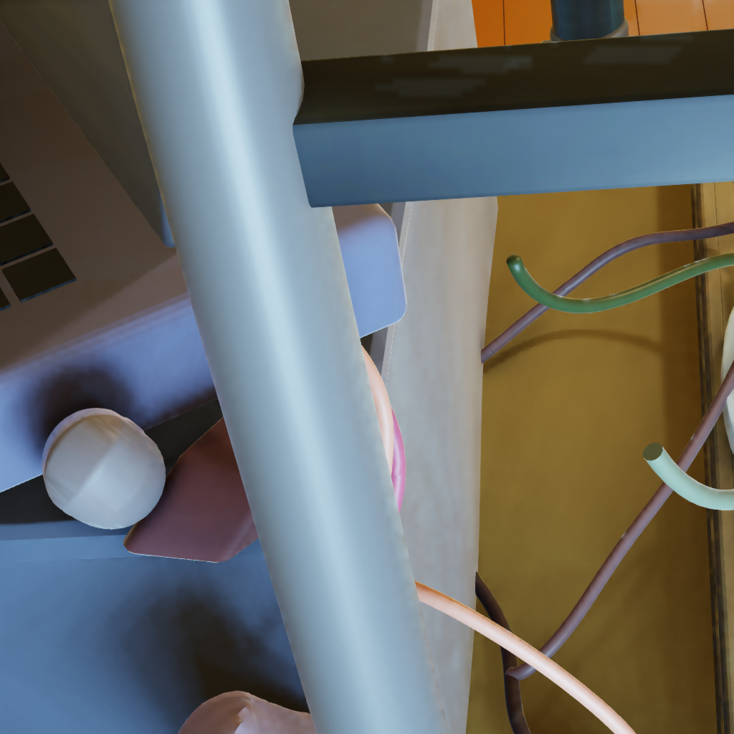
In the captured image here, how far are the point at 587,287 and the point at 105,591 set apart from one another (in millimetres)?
370

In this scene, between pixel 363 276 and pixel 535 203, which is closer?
pixel 363 276

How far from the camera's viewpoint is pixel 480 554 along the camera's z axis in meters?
0.790

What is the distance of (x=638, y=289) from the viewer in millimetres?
704

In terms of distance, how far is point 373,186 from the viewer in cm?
35.3

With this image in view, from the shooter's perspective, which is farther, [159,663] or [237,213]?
[159,663]

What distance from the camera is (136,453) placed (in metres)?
0.534

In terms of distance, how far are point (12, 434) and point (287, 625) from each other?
156mm

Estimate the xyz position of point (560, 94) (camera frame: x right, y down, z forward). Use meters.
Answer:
(0.033, -0.046, 0.341)

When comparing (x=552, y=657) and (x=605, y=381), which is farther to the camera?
(x=605, y=381)

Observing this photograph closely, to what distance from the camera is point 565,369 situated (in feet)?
2.832

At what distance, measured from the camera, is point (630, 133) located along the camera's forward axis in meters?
0.341

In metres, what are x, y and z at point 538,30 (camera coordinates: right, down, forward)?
(0.207, -0.406, 2.438)

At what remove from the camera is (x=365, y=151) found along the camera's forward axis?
0.348m

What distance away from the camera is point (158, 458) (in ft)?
1.794

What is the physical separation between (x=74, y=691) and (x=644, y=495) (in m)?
0.269

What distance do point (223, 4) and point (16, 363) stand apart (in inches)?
9.79
